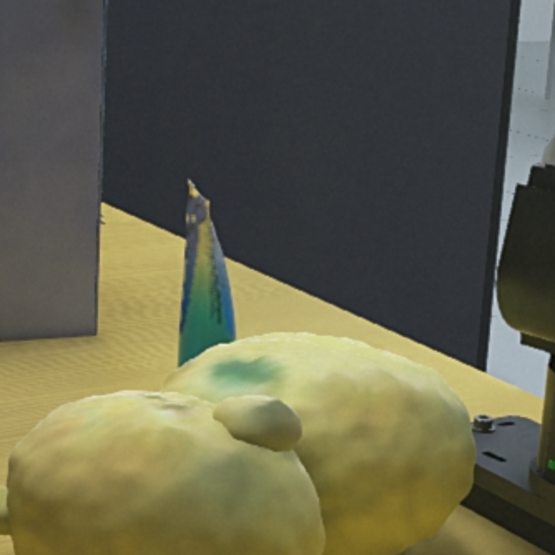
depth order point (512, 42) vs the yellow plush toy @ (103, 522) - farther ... point (512, 42)
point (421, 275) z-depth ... 2.35m
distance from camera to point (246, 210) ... 2.17m
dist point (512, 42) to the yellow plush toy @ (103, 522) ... 1.81m
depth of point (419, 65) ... 2.26m
